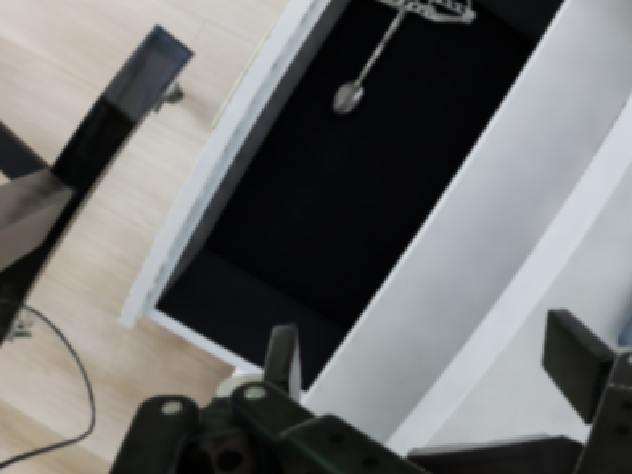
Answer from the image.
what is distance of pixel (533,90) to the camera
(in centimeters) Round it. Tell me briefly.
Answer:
Around 39 centimetres.
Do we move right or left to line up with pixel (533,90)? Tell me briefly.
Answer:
Pretty sure it's right.
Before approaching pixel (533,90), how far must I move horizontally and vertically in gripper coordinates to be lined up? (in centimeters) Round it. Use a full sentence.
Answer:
The gripper should go 14 centimetres to the right and 9 centimetres up.
